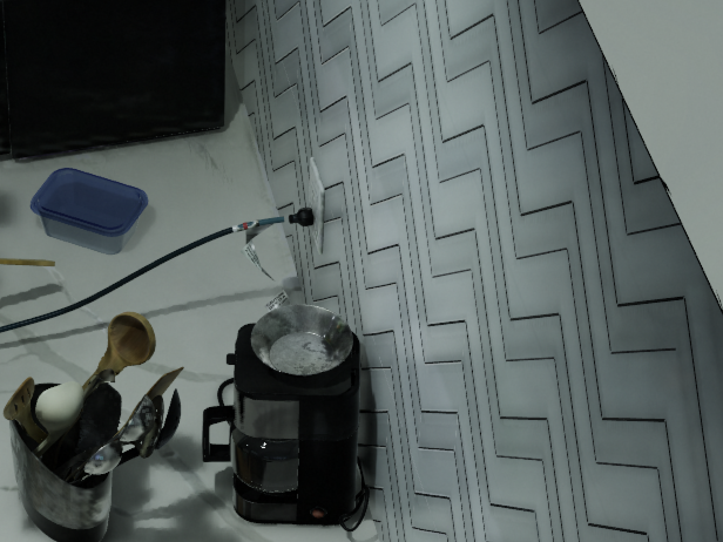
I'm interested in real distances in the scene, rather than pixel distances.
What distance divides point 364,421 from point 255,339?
0.722 feet

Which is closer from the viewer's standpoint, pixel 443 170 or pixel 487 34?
pixel 487 34

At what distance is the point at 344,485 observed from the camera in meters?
3.893

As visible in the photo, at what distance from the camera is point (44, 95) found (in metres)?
4.400

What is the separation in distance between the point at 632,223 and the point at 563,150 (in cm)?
21.3

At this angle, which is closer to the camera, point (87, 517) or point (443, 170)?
point (443, 170)

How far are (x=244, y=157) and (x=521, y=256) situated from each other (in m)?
1.613

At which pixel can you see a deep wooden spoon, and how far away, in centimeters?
(130, 333), 381.3 centimeters

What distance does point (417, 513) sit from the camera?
11.967 ft

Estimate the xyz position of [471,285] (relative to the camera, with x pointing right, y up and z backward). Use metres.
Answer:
(0.123, -0.016, -3.193)

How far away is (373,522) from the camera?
12.962 feet

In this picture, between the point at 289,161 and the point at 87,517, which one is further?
the point at 289,161

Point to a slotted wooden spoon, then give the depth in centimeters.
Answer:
(21, 418), 380.3 centimeters

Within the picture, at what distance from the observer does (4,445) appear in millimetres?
4033

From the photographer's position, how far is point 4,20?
428.7 centimetres

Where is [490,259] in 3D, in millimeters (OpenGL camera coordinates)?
(139, 12, -3091)

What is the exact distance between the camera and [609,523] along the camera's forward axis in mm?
2742

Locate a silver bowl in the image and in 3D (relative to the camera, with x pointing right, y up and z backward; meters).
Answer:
(286, 332), at (-0.101, -0.083, -3.855)

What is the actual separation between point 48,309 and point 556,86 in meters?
1.659

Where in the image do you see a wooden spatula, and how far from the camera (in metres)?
(38,262), 4.161 metres

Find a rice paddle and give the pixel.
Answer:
[61,414]

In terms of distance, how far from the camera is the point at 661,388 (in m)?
2.518
